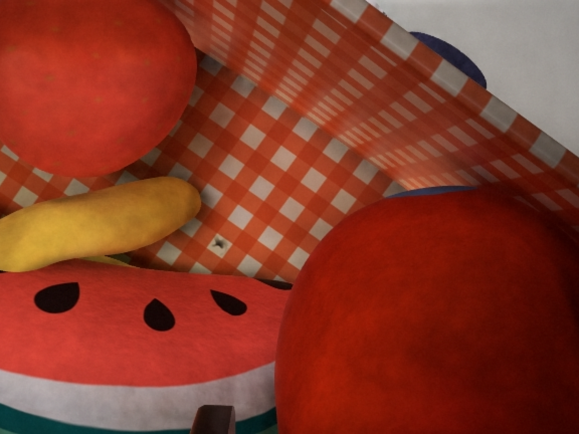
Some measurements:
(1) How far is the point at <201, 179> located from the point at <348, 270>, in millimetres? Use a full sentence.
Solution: In the real scene, the point at <201, 179> and the point at <348, 270> are separated by 92 millimetres, point to point.
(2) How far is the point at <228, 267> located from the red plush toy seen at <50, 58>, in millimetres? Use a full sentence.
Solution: In the real scene, the point at <228, 267> and the red plush toy seen at <50, 58> are separated by 91 millimetres, point to point.
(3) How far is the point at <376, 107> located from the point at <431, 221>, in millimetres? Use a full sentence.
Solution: In the real scene, the point at <376, 107> and the point at <431, 221> are separated by 30 millimetres, point to point.
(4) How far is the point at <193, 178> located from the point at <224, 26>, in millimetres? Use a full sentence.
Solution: In the real scene, the point at <193, 178> and the point at <224, 26> are separated by 61 millimetres, point to point.
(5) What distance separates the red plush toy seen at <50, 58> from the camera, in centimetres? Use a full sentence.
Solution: Looking through the camera, the red plush toy seen at <50, 58> is about 17.6 centimetres away.
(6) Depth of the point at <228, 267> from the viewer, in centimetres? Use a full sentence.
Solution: The camera is separated from the point at <228, 267> by 24.4 centimetres.
